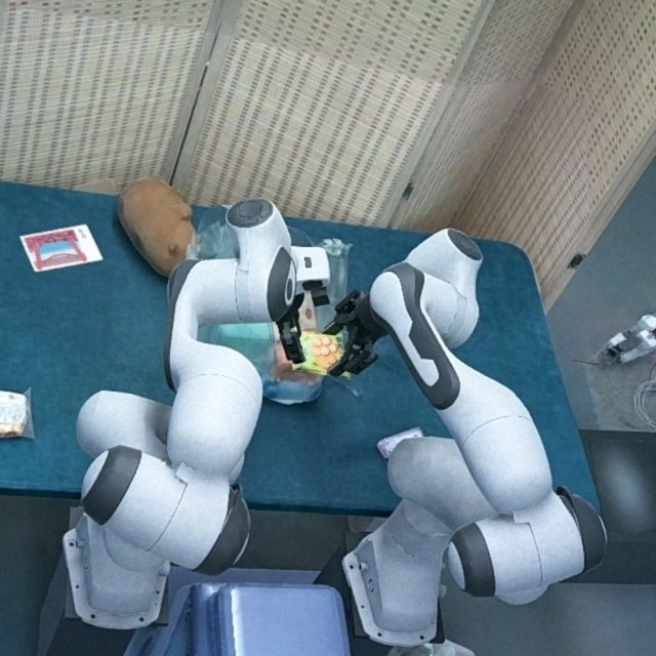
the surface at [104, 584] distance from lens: 2.01 m
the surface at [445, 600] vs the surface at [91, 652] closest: the surface at [91, 652]
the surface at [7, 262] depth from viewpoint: 2.43 m
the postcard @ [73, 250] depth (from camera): 2.50 m
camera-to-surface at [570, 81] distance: 2.89 m
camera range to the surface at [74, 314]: 2.41 m
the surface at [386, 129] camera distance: 2.67 m
